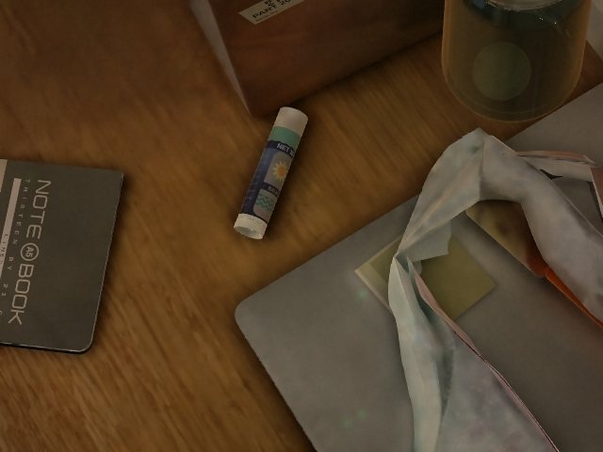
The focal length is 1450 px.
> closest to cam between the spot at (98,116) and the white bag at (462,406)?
The white bag at (462,406)
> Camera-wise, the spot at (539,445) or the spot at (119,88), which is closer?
The spot at (539,445)
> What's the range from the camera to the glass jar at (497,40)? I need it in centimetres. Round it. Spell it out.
Ninety centimetres
